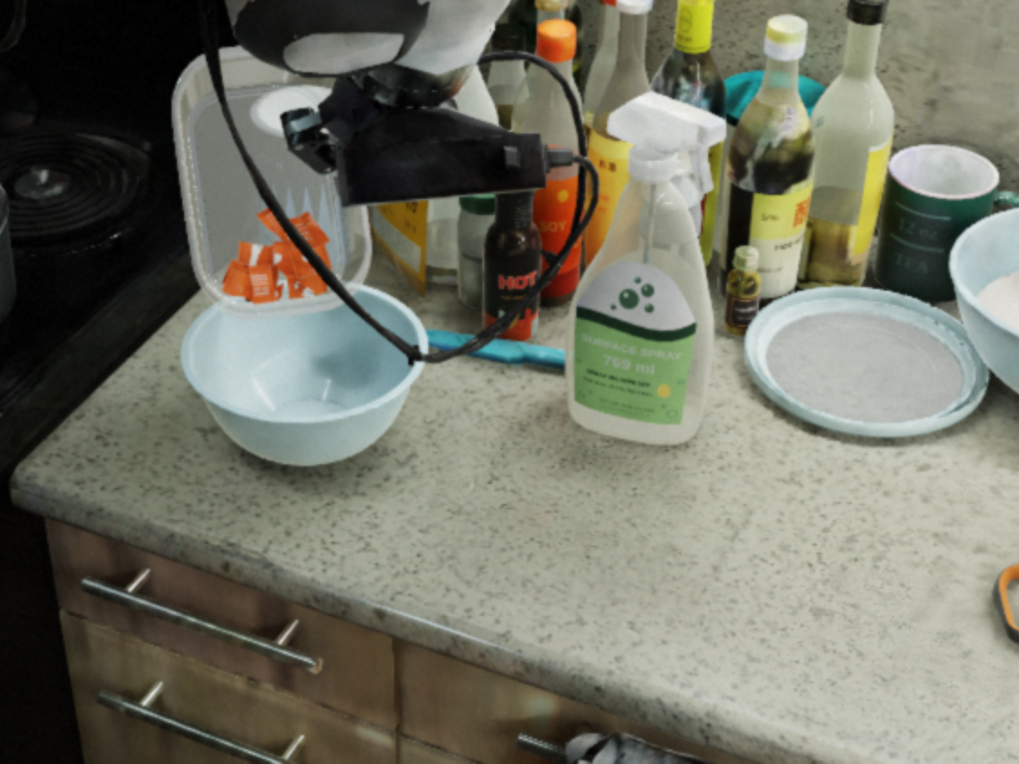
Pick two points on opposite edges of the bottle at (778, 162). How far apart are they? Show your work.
Actual size ≈ 6.8 cm
Endpoints: (728, 155), (814, 168)
Size in the image = sqrt((814 - 728)^2 + (168 - 155)^2) = 87 px
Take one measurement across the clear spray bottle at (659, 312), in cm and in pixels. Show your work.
Actual size ≈ 10.3 cm
Endpoints: (571, 304), (713, 317)
Size in the image = sqrt((713 - 571)^2 + (317 - 304)^2) = 143 px
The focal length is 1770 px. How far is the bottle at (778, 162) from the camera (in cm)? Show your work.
Depth = focal length * actual size / size in the image = 1770 * 6.8 / 87 = 138.3 cm
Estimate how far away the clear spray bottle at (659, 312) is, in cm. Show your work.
Depth = focal length * actual size / size in the image = 1770 * 10.3 / 143 = 127.5 cm
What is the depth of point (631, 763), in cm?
117.2
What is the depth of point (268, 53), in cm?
100.9
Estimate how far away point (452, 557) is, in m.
1.250
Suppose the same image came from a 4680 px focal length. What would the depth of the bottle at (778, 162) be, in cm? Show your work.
Depth = focal length * actual size / size in the image = 4680 * 6.8 / 87 = 365.8 cm
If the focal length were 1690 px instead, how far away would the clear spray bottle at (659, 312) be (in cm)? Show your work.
Depth = focal length * actual size / size in the image = 1690 * 10.3 / 143 = 121.7 cm
